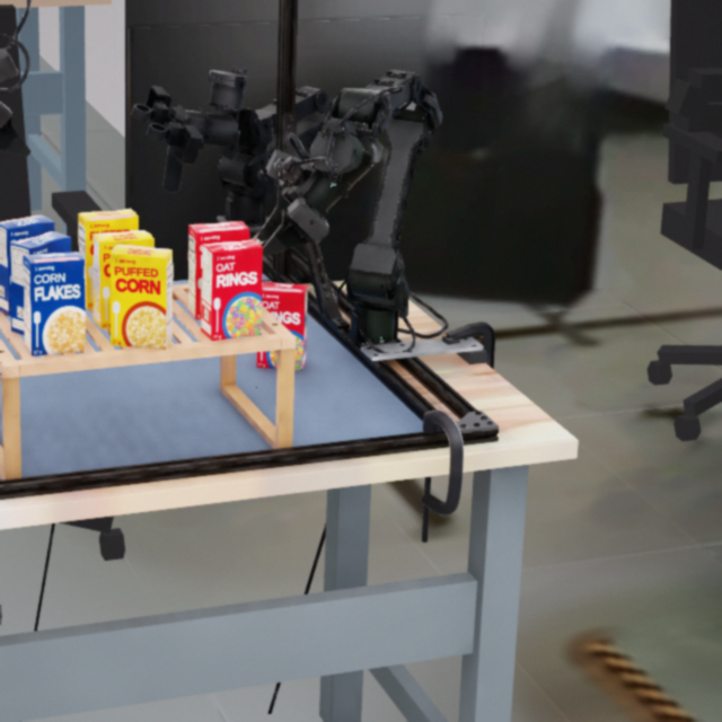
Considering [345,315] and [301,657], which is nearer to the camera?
[301,657]

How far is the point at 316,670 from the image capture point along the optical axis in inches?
119.76

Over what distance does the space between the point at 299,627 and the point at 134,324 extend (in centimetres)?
53.4

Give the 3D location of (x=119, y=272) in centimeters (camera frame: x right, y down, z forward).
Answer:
(-31.4, -11.5, 274.4)

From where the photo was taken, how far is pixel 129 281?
9.013 ft

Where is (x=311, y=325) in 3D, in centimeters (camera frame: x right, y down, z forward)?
(-7.9, -5.7, 338.6)

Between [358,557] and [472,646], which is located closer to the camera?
[472,646]

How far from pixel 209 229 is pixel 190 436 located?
0.970ft

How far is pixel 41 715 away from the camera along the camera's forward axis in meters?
2.906

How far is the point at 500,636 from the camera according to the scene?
3.113 meters

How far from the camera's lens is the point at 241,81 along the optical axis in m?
3.665

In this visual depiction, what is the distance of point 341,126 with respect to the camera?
2.907 metres

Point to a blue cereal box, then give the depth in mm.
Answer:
[51,331], 2726 mm

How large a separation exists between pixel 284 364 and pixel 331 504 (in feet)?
2.849

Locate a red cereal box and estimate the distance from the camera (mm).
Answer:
(238,316), 2812 mm

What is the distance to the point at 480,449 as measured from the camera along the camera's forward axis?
9.629 ft

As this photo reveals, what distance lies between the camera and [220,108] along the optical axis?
144.60 inches

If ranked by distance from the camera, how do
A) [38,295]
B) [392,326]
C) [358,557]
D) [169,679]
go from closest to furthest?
1. [38,295]
2. [169,679]
3. [392,326]
4. [358,557]

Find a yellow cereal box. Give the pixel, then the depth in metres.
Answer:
[149,269], 2.737 metres

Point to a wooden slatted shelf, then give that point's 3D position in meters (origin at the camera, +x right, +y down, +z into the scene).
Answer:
[271,331], at (-0.122, -0.041, 2.864)

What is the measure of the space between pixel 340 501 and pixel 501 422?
0.670 metres
